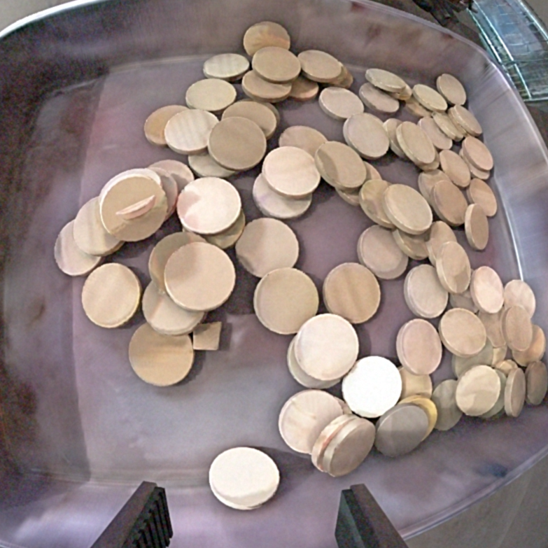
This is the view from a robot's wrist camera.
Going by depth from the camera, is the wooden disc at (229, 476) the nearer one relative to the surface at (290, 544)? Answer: No.
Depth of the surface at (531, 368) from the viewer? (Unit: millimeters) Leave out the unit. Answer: 161
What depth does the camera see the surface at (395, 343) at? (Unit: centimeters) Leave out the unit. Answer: 16.9
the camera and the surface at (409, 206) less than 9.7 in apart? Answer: Yes.
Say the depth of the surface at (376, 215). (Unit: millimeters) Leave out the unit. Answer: 166
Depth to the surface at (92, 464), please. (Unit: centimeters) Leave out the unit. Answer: 12.3
